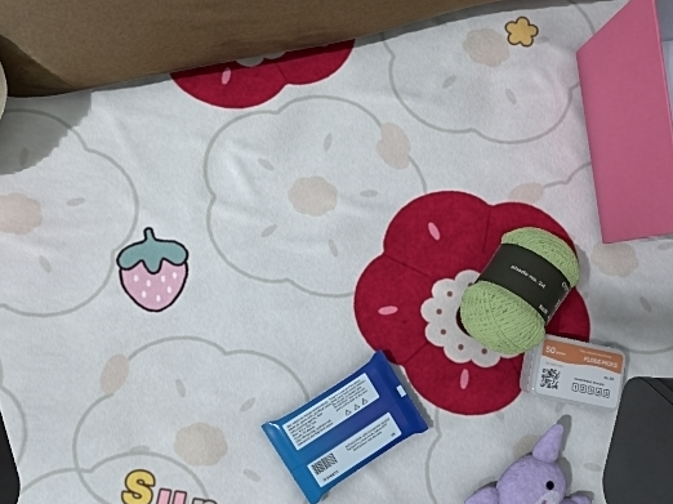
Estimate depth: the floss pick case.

about 0.445 m

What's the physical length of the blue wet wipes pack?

about 0.129 m

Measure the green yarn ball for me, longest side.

about 0.115 m

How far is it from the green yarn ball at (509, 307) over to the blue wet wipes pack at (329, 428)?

about 0.191 m

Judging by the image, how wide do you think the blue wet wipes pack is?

about 0.075 m

